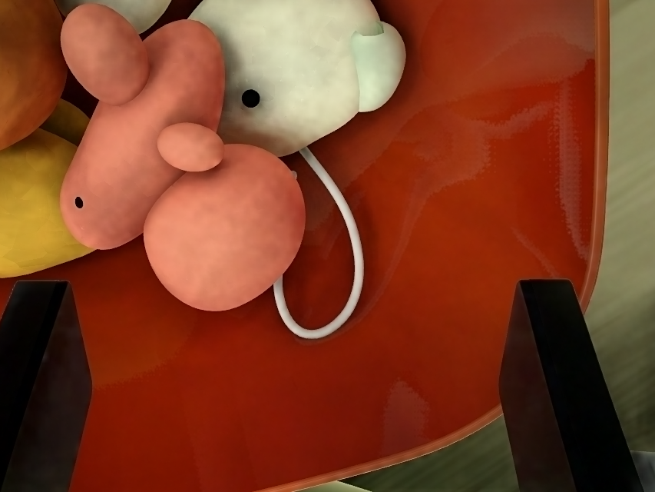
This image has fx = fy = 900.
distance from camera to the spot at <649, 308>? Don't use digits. twenty-eight centimetres
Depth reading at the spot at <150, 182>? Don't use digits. seventeen centimetres
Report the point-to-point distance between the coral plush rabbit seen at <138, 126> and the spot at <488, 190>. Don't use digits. seven centimetres
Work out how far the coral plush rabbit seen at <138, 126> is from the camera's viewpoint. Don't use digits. seventeen centimetres
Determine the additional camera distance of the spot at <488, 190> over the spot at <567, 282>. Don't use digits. seven centimetres
